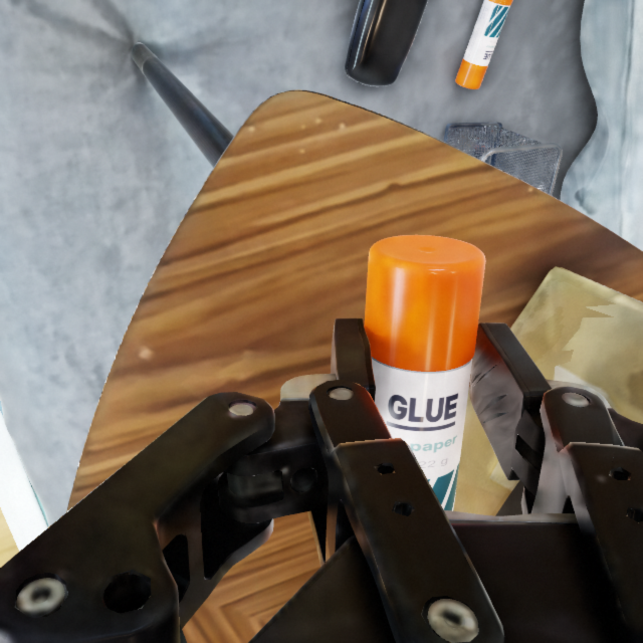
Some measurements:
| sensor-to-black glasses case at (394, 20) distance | 64.8 centimetres |
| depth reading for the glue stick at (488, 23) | 68.4 centimetres |
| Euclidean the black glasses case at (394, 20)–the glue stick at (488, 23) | 10.6 centimetres |
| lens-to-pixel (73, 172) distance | 64.9 centimetres |
